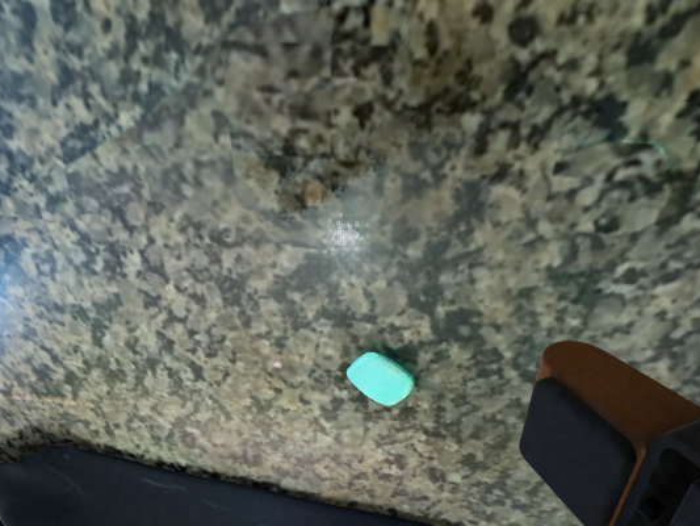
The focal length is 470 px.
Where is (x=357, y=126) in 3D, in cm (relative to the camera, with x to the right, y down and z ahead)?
(0.3, -4.9, 17.0)

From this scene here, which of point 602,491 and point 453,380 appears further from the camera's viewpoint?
point 453,380

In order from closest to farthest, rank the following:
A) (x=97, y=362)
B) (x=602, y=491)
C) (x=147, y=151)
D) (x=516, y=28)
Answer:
(x=602, y=491), (x=516, y=28), (x=147, y=151), (x=97, y=362)

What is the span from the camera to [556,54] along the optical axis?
148 mm

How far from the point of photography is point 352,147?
0.174 m

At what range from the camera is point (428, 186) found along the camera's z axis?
0.176 m

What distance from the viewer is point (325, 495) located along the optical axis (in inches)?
11.27

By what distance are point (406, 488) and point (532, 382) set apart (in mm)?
105

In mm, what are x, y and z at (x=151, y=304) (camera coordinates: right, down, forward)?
(-99, 21, 232)

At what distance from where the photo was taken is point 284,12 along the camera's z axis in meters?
0.155

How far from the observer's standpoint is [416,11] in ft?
0.487

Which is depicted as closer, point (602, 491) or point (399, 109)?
point (602, 491)

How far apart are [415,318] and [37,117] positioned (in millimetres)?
180

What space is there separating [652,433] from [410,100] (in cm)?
12.1

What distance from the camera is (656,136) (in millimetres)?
155

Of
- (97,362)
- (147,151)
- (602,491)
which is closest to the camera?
(602,491)

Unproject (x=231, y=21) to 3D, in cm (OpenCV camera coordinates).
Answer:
(-4.0, -8.2, 15.9)

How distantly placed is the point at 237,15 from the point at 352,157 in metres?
0.062

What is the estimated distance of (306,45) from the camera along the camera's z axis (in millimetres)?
159

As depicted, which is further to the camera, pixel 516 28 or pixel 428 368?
pixel 428 368

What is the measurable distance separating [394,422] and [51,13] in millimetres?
230

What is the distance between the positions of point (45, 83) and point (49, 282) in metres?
0.103

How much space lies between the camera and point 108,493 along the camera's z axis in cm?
31.8
